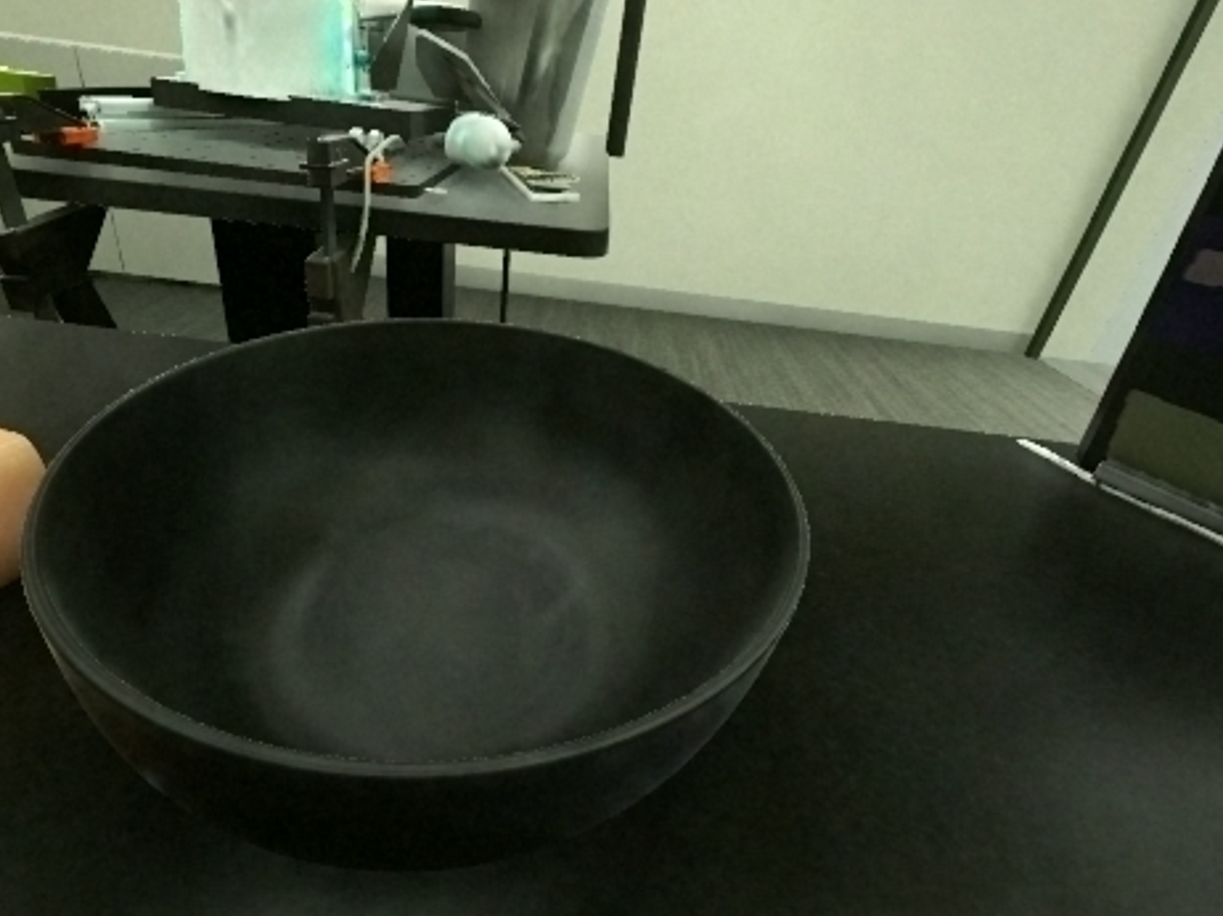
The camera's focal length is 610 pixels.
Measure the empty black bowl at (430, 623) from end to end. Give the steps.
True span: about 14.2 cm
Endpoints: (26, 595), (798, 595)
Apparent span = 798 - 26 = 772 px
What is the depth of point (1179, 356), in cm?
26.1
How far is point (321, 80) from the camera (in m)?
0.539
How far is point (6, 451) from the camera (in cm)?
17.3
